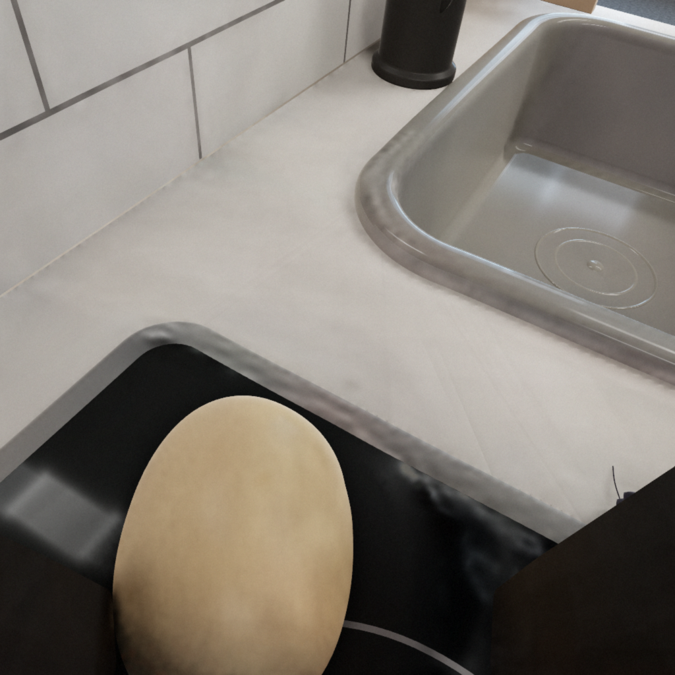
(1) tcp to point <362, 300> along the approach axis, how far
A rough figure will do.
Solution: around 8 cm
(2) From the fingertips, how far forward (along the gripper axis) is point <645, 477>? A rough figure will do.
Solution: around 5 cm
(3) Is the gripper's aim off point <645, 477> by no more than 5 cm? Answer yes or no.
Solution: no
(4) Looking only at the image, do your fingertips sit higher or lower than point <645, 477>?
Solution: lower
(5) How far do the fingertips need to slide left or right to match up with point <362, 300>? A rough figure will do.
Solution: right: 1 cm
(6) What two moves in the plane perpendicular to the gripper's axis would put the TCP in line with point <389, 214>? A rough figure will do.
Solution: right: 2 cm, up: 6 cm
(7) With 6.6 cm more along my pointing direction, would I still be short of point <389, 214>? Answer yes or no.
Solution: yes
